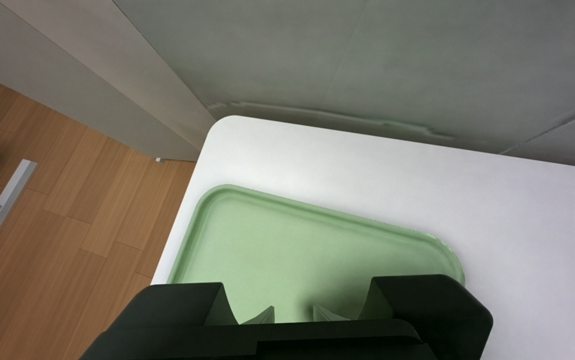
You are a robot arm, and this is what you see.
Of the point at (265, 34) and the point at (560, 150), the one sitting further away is the point at (560, 150).
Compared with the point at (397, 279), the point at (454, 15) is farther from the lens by 80 millimetres.
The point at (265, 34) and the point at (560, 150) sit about 311 millimetres from each other.
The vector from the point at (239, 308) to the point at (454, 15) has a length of 285 millimetres.
